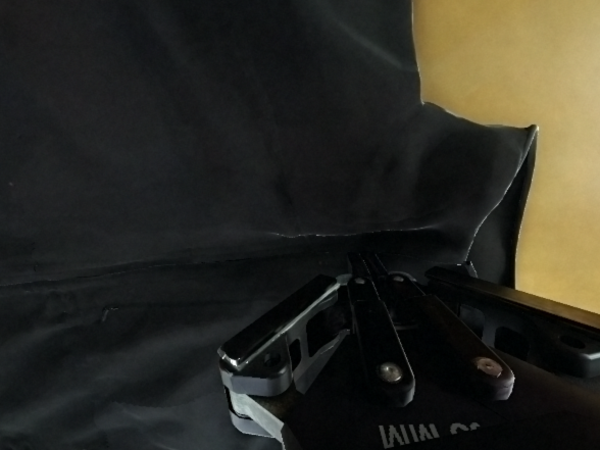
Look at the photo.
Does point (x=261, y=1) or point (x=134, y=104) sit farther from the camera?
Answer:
Point (x=134, y=104)
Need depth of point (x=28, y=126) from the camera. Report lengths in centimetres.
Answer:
About 16 centimetres
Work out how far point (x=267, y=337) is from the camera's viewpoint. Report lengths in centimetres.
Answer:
About 9 centimetres
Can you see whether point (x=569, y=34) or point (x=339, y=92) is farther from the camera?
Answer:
Point (x=569, y=34)
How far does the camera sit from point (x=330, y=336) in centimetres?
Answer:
About 12 centimetres
